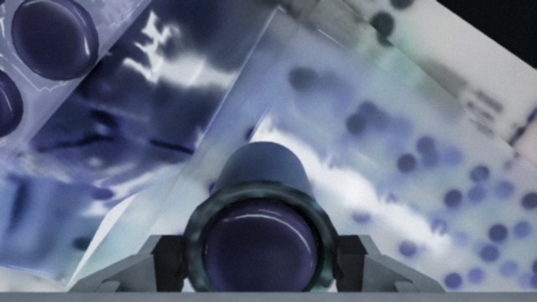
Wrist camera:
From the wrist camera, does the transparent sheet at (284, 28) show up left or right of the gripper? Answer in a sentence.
Relative to the gripper, the transparent sheet at (284, 28) is on the right.
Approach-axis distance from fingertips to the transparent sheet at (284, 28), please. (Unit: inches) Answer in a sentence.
The approach-axis offset between the TCP and the transparent sheet at (284, 28) is 4.0 inches.
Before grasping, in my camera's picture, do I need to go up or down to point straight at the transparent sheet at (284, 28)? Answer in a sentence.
To point right at the transparent sheet at (284, 28), the image-frame shift for the gripper is up.
